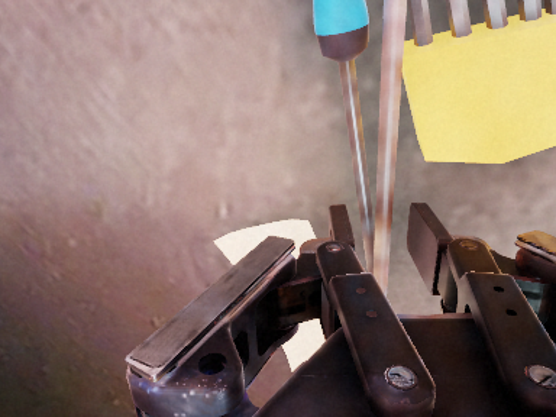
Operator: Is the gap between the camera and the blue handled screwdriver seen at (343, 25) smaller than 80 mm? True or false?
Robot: False.
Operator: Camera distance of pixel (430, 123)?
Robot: It's 133 mm away.
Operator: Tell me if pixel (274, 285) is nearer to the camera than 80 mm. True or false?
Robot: False.
